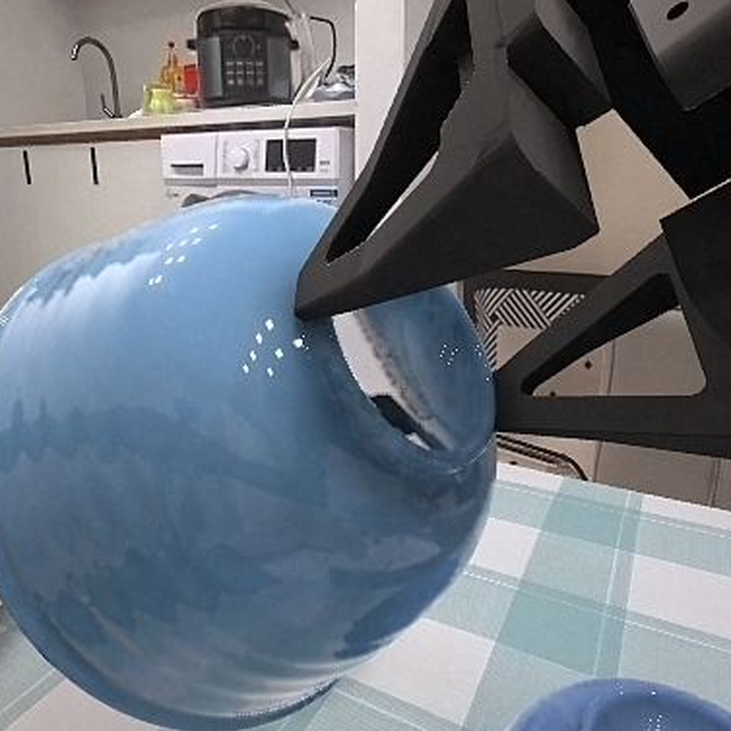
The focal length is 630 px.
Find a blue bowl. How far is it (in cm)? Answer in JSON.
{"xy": [239, 518], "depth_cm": 13.3}
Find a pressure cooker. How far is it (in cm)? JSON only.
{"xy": [233, 45], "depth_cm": 174.1}
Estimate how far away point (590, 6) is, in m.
0.110
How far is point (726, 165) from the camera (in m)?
0.130
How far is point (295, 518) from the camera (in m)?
0.134
